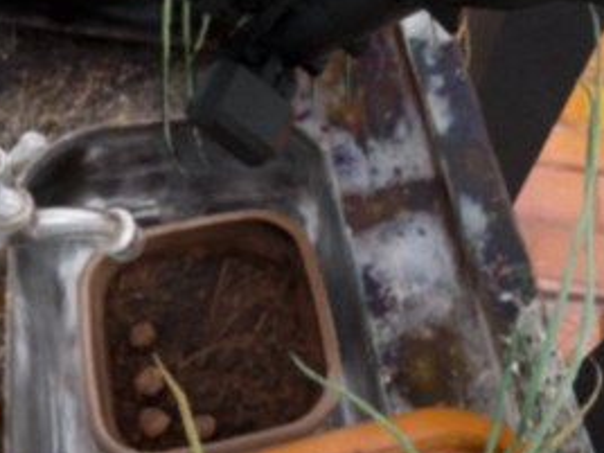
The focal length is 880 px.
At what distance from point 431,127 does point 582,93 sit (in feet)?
3.988

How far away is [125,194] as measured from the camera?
3.087 ft

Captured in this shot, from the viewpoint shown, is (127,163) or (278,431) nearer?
(278,431)

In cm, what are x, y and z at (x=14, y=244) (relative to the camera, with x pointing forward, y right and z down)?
(44.2, -14.2, 0.8)

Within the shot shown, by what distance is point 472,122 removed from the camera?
2.691ft

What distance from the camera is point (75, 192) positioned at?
0.900 meters

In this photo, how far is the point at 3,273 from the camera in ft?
2.487

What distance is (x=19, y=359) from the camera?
2.501 ft

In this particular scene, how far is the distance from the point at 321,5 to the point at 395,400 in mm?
354

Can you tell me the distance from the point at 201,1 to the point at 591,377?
53.1 centimetres

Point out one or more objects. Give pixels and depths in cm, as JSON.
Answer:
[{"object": "metal tap", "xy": [111, 224], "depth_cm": 45.5}]

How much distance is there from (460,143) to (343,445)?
0.405 m

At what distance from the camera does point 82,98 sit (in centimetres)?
84.0

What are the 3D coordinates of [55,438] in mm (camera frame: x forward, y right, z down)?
(832, -226, 193)

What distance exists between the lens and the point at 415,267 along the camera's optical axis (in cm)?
77.7

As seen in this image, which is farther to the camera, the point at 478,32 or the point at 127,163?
the point at 478,32

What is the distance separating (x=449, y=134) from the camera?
2.670 ft
